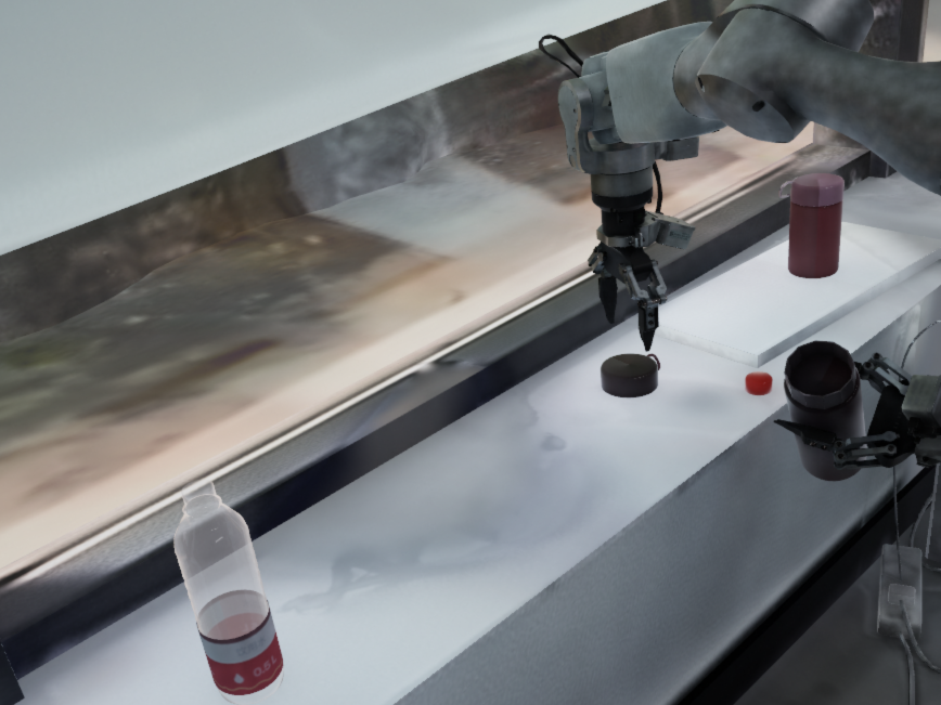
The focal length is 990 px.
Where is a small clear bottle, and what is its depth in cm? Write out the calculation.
Position in the image: (242, 603)
Edges: (191, 601), (261, 581)
Size in the image = √((261 − 191)² + (601 − 581)²) = 73 px
Real size ≈ 6.0 cm
Depth = focal length × real size / size in the image = 990 × 6.0 / 73 = 81.4 cm
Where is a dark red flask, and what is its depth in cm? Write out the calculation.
Position in the image: (823, 234)
Edges: (813, 278), (816, 207)
Size in the image = √((816 − 813)² + (278 − 207)²) = 71 px
Real size ≈ 10.4 cm
Depth = focal length × real size / size in the image = 990 × 10.4 / 71 = 145.0 cm
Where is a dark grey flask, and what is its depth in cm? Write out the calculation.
Position in the image: (824, 386)
Edges: (818, 341), (826, 429)
Size in the image = √((826 − 818)² + (429 − 341)²) = 88 px
Real size ≈ 9.1 cm
Depth = focal length × real size / size in the image = 990 × 9.1 / 88 = 102.4 cm
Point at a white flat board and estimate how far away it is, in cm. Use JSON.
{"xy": [730, 313], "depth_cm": 135.0}
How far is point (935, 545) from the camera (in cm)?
143.5
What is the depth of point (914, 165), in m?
0.642
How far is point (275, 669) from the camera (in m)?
0.862
